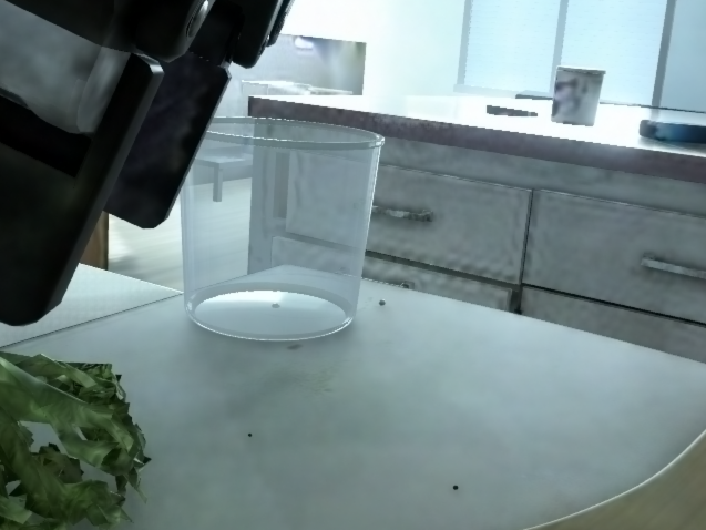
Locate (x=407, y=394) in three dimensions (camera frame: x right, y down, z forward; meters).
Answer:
(0.016, 0.037, 0.229)

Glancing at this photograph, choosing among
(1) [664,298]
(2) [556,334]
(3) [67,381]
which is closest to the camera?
(3) [67,381]

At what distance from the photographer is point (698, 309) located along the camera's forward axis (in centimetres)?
117.4

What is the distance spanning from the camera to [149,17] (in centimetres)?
8.9

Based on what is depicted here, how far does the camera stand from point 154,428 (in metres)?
0.20

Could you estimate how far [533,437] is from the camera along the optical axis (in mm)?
208

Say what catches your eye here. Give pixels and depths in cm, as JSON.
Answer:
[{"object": "dark blue block", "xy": [699, 130], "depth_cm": 129.9}, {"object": "clear cup", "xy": [305, 252], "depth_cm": 25.1}, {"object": "tub", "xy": [570, 109], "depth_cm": 146.8}]

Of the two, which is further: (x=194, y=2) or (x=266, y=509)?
(x=266, y=509)

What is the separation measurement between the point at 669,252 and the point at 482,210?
0.31m

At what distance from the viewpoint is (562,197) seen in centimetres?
125.5

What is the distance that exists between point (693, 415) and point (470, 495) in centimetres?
8.7

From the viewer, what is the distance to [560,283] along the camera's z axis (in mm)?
1283

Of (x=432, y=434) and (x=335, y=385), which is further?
(x=335, y=385)

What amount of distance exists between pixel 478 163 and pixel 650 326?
1.265 feet

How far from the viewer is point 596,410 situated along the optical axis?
226 mm

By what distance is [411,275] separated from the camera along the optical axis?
138.2 centimetres

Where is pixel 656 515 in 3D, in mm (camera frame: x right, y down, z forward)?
(62, 51, 162)

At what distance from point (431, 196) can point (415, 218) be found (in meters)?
0.05
